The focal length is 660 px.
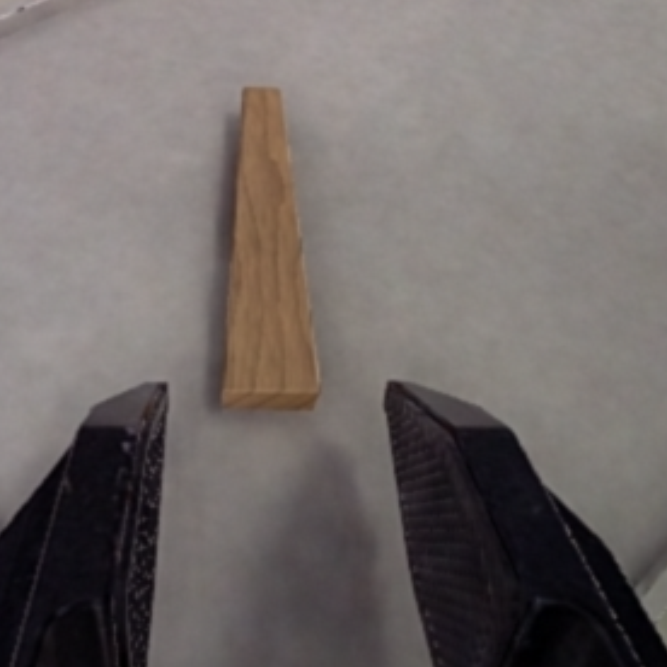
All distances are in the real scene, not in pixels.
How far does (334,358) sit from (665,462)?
0.213ft

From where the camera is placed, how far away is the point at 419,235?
154 millimetres

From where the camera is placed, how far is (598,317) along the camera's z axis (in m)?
0.15

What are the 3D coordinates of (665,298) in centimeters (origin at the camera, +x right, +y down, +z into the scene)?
(7.0, -0.7, 15.6)

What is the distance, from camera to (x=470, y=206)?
161mm

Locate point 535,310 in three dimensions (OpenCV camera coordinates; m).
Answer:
(0.041, -0.004, 0.148)

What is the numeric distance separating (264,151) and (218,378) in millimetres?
54

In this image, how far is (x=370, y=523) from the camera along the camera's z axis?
4.57 inches

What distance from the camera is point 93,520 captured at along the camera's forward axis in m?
0.06

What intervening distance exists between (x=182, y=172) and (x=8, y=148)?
0.04m

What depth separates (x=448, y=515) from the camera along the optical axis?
0.08 m

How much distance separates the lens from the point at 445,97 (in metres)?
0.18

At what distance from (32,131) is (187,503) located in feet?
0.32

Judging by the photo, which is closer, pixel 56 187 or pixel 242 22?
pixel 56 187

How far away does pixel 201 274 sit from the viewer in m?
0.14
